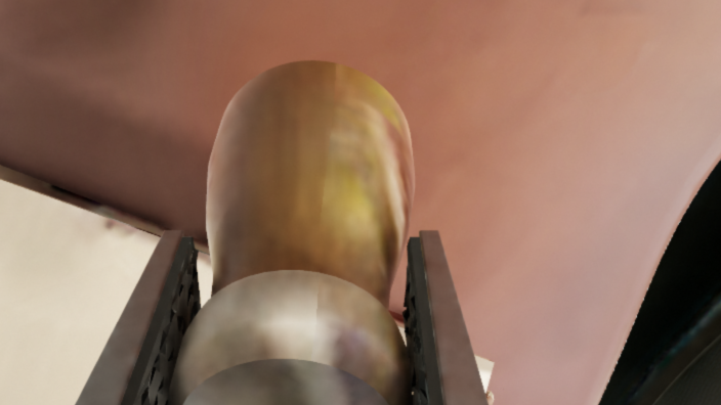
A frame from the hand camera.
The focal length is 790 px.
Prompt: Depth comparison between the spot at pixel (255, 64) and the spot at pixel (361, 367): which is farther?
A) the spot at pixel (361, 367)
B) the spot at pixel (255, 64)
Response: B

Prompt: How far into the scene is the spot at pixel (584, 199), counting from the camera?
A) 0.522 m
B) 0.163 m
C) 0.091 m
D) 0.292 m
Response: A

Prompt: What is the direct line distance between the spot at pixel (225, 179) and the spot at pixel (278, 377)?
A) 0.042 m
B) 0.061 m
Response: B

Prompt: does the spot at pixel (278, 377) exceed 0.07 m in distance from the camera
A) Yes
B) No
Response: A

